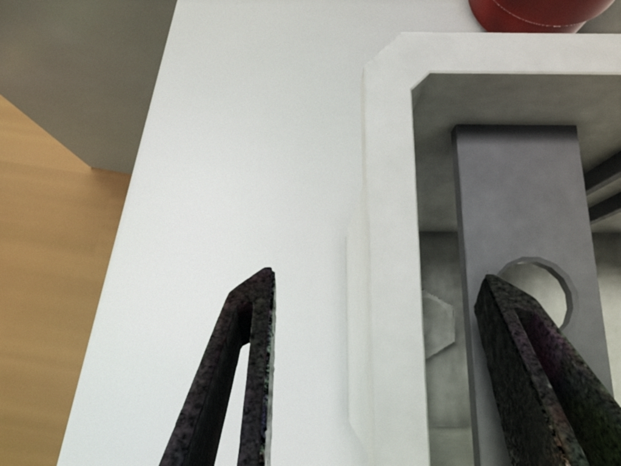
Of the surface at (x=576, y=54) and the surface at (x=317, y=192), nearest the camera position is the surface at (x=576, y=54).
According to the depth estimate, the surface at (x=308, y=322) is 23.2 cm from the camera.
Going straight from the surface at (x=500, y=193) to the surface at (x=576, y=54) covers 3.5 cm.
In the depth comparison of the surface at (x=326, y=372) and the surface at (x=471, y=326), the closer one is the surface at (x=471, y=326).
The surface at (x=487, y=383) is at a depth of 11.0 cm.
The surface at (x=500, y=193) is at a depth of 12.1 cm.
